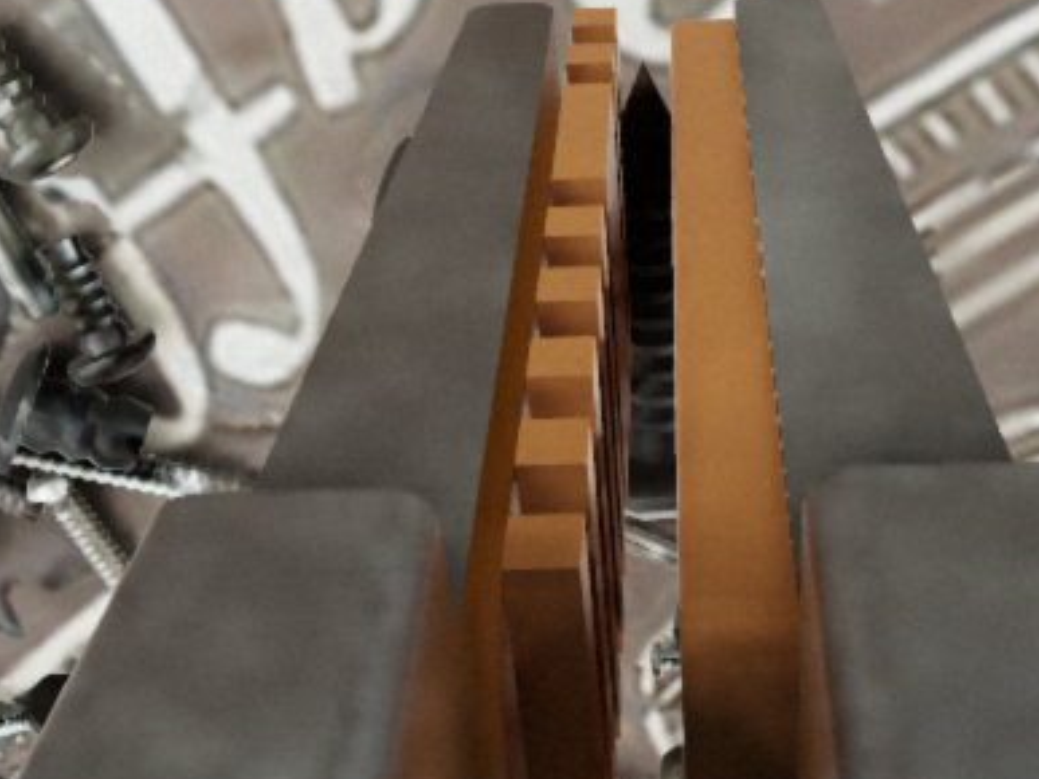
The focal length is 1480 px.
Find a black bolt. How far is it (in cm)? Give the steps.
Location: (38, 428)
Endpoints: (0, 398), (139, 451)
Apparent size = √((139 − 0)² + (451 − 398)²) = 149 px
Real size ≈ 1.4 cm
Depth = focal length × real size / apparent size = 1480 × 1.4 / 149 = 13.9 cm
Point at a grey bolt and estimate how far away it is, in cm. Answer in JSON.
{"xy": [49, 138], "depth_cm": 12.6}
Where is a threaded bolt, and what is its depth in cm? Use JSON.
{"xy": [73, 503], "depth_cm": 15.2}
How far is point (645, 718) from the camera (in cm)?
16.2
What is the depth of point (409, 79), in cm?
12.8
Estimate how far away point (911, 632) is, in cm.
2.9
